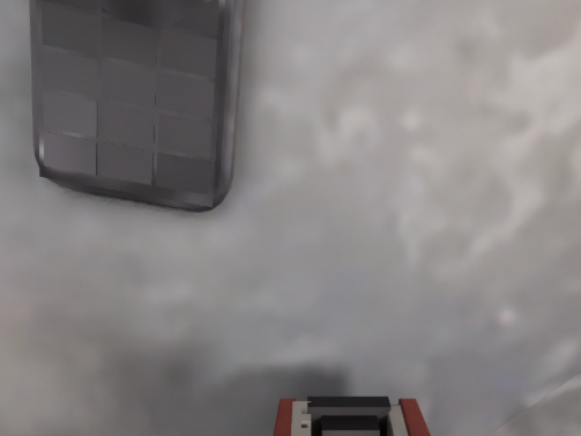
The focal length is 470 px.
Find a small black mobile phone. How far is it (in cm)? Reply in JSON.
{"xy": [157, 100], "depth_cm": 11.0}
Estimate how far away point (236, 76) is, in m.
0.112
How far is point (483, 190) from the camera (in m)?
0.127
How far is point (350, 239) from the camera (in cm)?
13.0
